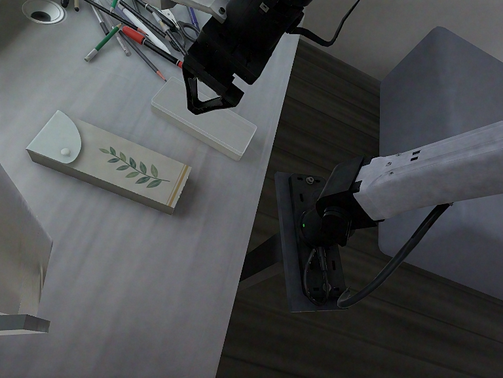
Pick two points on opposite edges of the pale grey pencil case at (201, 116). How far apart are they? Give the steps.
Physical span ≈ 16.6 cm
Edge pixels: (157, 91), (248, 143)
Span in pixels = √((248 - 157)² + (143 - 91)²) = 105 px
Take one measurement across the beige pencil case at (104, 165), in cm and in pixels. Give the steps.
Physical span ≈ 7.5 cm
Edge pixels: (96, 186), (118, 135)
Span in pixels = √((118 - 96)² + (186 - 135)²) = 56 px
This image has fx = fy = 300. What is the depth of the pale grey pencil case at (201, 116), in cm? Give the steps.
Depth = focal length · physical span / span in pixels = 300 · 16.6 / 105 = 47.4 cm
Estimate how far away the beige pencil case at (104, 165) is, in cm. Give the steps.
Depth = focal length · physical span / span in pixels = 300 · 7.5 / 56 = 40.2 cm
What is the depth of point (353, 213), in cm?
36.8
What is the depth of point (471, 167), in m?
0.263
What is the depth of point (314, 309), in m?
0.437
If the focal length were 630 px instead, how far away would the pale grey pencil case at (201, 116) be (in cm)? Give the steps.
Depth = focal length · physical span / span in pixels = 630 · 16.6 / 105 = 99.6 cm
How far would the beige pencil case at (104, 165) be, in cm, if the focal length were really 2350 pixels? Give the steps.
Depth = focal length · physical span / span in pixels = 2350 · 7.5 / 56 = 314.7 cm
